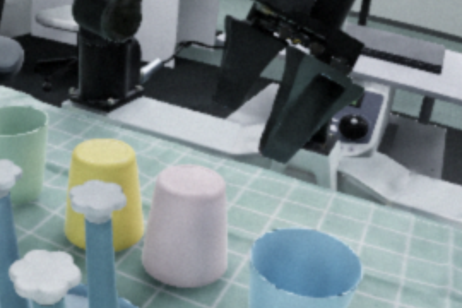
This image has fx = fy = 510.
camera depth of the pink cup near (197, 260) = 404 mm
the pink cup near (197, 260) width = 65 mm
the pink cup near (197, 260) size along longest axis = 102 mm
